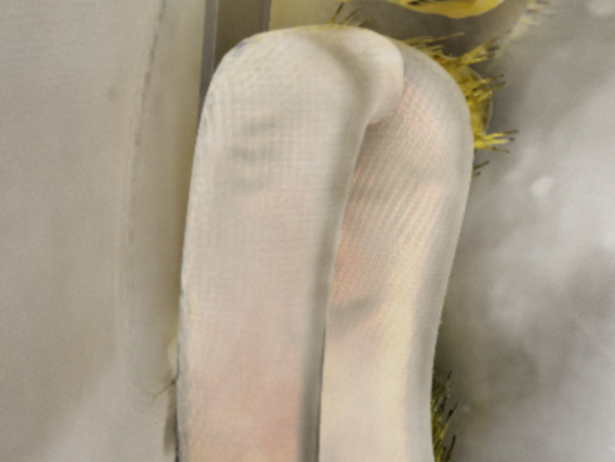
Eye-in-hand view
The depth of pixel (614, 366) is 5.9 inches.
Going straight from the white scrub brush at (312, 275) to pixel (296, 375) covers 0.7 inches.
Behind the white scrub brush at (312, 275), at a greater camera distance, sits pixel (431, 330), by 1.1 inches.
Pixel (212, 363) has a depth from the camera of 3.8 inches.
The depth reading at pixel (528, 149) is 5.8 inches.
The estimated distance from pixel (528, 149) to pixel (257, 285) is 3.4 inches.
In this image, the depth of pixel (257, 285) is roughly 3.7 inches.
